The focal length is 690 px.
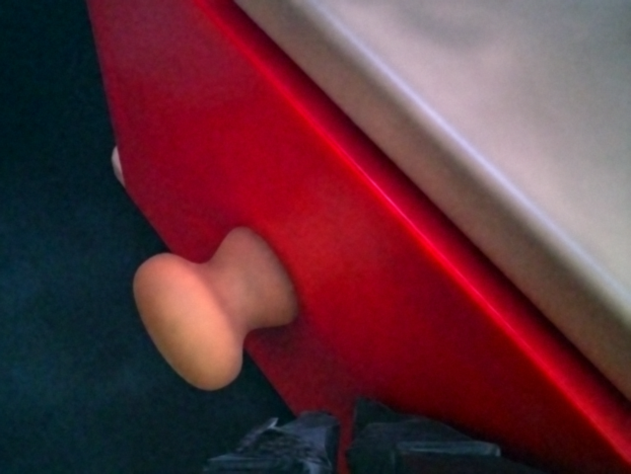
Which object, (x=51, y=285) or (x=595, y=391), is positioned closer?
(x=595, y=391)

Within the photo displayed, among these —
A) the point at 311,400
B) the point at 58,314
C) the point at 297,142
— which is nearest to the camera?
the point at 297,142

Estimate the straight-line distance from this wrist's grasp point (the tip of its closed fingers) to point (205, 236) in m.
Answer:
0.050

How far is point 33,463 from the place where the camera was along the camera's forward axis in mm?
151

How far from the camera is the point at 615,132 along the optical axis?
6.9cm

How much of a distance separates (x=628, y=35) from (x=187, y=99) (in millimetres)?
63

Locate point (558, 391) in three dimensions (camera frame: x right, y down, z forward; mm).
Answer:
(24, 15, 67)

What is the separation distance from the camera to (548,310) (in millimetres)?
67

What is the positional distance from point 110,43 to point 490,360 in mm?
91

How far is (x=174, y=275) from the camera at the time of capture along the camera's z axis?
10.4 cm

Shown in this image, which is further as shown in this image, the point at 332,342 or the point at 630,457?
the point at 332,342

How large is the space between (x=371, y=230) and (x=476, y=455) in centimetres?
2.8

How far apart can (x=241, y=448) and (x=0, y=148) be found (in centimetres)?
14.5

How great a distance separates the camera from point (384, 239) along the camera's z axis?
0.080m

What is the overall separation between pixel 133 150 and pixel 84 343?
0.050m

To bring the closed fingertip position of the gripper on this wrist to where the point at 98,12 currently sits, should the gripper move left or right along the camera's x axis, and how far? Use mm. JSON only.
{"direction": "left", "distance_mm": 43}

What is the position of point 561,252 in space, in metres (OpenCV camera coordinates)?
(0.022, 0.001, 0.062)

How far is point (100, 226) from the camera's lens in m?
0.184

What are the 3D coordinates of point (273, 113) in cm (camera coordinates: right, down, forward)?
(-0.5, -1.6, 8.7)

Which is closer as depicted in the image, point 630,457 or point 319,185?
point 630,457

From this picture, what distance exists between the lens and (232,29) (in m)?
0.086

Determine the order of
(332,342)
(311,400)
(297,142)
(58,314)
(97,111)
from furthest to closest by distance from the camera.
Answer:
(97,111)
(58,314)
(311,400)
(332,342)
(297,142)

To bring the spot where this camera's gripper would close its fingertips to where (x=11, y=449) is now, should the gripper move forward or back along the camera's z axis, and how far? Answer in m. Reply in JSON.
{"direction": "forward", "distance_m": 0.044}

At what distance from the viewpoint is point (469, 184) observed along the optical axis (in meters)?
0.067

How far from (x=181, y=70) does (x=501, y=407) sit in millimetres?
66

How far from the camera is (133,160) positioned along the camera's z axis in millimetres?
155

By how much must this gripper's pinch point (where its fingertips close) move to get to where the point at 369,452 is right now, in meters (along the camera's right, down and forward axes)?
(0.003, -0.004, -0.026)
